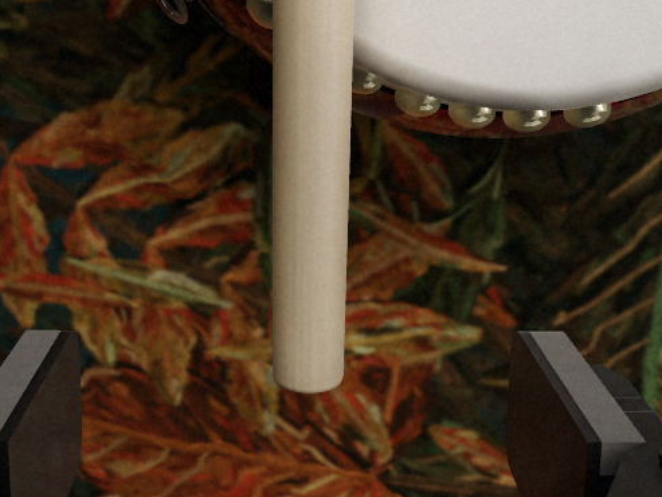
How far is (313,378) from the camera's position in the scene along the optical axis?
0.698 feet

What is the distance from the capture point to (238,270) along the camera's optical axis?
0.341 m

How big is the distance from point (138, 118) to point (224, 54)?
0.035 meters

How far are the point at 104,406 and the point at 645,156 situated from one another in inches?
7.90

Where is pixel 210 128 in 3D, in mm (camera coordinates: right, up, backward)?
(-39, 39, -327)

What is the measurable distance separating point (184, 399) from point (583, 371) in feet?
0.777

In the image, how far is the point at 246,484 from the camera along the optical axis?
36.5cm

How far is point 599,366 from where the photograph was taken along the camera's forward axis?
0.148 metres

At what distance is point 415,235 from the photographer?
0.341 metres

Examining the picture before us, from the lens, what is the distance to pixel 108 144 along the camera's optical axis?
0.327 meters

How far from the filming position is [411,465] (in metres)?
0.366

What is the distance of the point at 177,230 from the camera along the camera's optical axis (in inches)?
13.25

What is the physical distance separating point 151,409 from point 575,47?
0.207m

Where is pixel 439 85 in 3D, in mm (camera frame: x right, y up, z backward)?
(23, 34, -212)

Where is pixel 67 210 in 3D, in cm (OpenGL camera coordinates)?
(-8.6, 1.3, -33.2)

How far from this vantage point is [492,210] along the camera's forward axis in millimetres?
339
